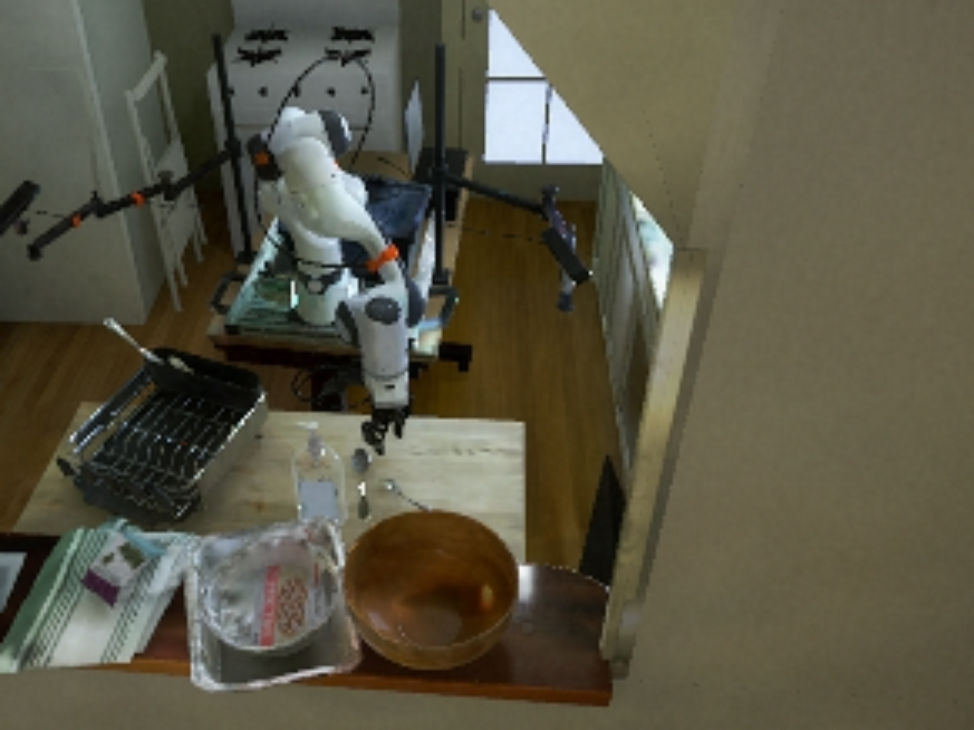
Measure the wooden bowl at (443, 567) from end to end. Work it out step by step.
Physical size ~ 28.5 cm
Edges: (341, 589), (518, 589)
Apparent size = 518 - 341 = 177 px
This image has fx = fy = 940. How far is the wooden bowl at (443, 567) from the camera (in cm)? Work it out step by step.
Distance = focal length * physical size / apparent size = 940 * 28.5 / 177 = 151.4 cm
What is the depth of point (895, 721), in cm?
151.4
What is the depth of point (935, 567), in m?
1.280
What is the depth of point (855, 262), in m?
0.998
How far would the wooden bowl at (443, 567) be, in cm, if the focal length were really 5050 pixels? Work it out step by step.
Distance = focal length * physical size / apparent size = 5050 * 28.5 / 177 = 813.1 cm
